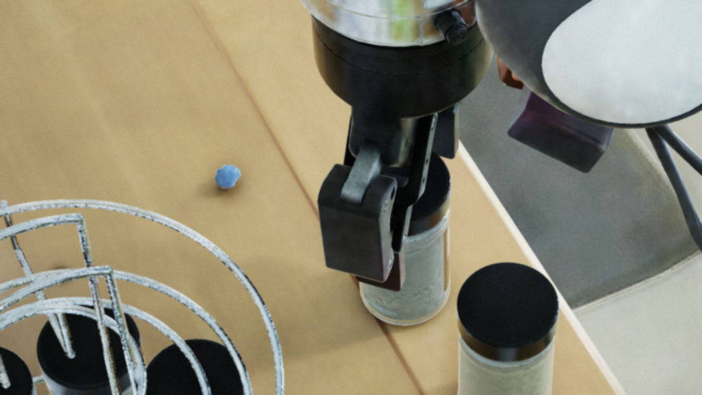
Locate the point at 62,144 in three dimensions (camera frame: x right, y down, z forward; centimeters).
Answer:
(-14.8, -2.7, 114.3)

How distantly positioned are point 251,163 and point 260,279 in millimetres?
71

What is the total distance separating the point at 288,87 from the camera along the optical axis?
1159 mm

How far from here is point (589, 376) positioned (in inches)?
41.41

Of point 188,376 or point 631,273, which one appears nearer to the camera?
point 188,376

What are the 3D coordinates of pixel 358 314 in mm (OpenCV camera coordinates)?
(3, 56, 1077)

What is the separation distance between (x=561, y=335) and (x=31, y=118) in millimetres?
299

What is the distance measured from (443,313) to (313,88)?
15.4 centimetres

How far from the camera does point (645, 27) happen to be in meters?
0.707

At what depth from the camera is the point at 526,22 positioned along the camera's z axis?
0.720m

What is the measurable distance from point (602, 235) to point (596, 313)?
0.085 m

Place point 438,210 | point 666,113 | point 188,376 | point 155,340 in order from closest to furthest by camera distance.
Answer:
point 666,113, point 188,376, point 438,210, point 155,340

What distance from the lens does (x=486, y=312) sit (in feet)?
3.176

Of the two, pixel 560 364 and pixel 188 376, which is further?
pixel 560 364

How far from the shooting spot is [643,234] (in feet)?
7.091

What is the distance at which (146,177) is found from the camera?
112.9 centimetres

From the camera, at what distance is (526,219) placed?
2177 mm
